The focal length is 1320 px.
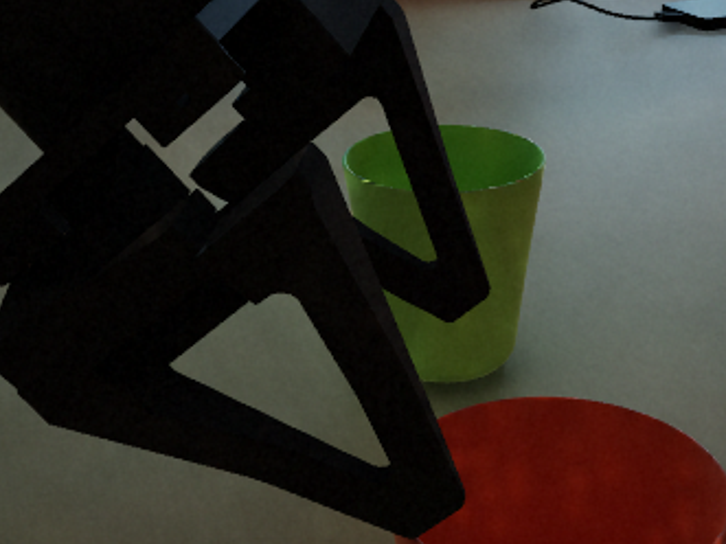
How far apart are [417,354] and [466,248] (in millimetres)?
177

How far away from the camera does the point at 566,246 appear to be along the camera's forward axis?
63.1 centimetres

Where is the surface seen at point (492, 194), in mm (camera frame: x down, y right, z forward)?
(-28, 46, 467)

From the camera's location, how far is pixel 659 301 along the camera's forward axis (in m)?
0.57

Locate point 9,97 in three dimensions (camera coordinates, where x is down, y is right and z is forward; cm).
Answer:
(-3.4, -7.0, 25.8)

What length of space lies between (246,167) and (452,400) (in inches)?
7.73

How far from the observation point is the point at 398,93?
0.32 m

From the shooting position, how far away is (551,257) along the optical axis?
0.62 meters

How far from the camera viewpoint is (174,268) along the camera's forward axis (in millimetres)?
217

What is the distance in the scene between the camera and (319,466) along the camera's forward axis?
0.25 metres

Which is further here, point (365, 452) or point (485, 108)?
point (485, 108)

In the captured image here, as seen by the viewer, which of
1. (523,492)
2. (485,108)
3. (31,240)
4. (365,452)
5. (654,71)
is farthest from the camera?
(654,71)

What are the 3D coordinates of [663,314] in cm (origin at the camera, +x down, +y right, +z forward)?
(1.8, 12.8, 56.3)

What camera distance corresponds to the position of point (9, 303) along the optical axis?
238 mm

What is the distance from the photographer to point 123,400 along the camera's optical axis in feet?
0.76

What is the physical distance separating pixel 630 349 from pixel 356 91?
0.831 ft

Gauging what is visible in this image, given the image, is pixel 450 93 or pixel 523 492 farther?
pixel 450 93

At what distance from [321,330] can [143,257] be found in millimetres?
33

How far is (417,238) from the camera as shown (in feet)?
1.56

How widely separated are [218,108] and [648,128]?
0.27 meters

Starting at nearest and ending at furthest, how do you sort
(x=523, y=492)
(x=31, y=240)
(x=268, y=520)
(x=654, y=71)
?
(x=31, y=240) < (x=523, y=492) < (x=268, y=520) < (x=654, y=71)

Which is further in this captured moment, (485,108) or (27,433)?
(485,108)

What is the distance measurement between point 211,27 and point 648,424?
15.9 centimetres
